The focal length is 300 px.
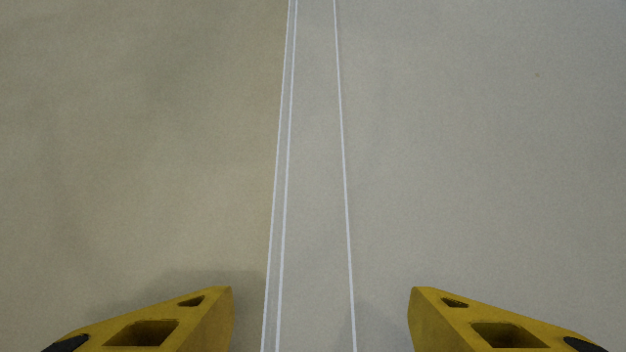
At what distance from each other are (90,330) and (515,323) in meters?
0.09

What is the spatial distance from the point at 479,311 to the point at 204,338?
0.213 feet

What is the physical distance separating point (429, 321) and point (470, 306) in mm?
11

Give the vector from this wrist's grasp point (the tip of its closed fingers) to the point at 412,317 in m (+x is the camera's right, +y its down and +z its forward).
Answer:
(0.027, 0.004, -0.002)

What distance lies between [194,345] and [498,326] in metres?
0.07

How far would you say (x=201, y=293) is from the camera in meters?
0.08

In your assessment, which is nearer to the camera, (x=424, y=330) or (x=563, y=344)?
(x=563, y=344)

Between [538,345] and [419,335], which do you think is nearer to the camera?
[538,345]

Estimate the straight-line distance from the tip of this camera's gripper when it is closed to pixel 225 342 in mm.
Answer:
29

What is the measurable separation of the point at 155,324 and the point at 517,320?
82 millimetres

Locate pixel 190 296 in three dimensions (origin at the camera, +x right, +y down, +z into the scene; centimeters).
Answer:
(-3.2, 3.2, 8.0)

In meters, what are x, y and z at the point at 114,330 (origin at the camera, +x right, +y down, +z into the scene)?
(-0.041, 0.032, 0.063)

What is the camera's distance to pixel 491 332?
69 mm

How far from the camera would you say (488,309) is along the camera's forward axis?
0.07 m

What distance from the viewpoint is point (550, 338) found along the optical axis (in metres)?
0.06

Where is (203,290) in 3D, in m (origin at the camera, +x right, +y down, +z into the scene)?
(-0.030, 0.032, 0.083)

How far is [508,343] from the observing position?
0.07m

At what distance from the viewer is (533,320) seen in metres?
0.07

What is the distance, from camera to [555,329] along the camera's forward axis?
6.5cm

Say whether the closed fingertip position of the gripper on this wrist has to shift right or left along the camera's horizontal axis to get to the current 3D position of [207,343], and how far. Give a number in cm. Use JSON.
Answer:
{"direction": "left", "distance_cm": 2.8}

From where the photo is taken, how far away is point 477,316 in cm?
7.0

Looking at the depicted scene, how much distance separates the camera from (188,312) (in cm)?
7.1

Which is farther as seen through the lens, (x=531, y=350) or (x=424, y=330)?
(x=424, y=330)
